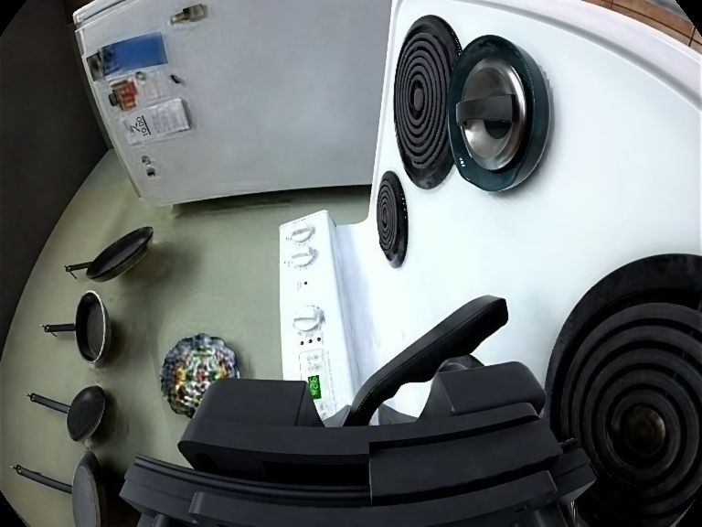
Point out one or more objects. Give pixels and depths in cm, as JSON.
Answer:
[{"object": "large hanging frying pan", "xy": [89, 458], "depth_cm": 34.4}]

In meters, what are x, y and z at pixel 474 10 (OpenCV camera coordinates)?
(0.116, -0.237, 0.178)

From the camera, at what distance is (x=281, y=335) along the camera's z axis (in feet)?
1.836

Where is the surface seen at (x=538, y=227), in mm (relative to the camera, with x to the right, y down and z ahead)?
(136, -26, 177)

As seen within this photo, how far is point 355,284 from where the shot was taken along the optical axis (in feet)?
2.158

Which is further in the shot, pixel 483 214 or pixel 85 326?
pixel 85 326

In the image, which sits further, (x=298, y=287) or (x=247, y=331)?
(x=247, y=331)

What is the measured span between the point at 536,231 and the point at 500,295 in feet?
0.246

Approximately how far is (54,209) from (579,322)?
1.861m

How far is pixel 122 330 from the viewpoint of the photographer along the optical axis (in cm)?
65.4

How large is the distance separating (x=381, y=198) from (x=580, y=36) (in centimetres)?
48.3

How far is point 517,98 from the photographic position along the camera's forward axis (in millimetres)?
150

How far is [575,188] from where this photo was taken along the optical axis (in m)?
0.137

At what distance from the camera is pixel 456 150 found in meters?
0.248

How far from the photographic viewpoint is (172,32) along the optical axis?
43.7cm

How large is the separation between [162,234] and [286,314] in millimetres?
667

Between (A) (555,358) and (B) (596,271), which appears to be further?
(A) (555,358)

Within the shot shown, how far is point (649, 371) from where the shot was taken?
0.253ft
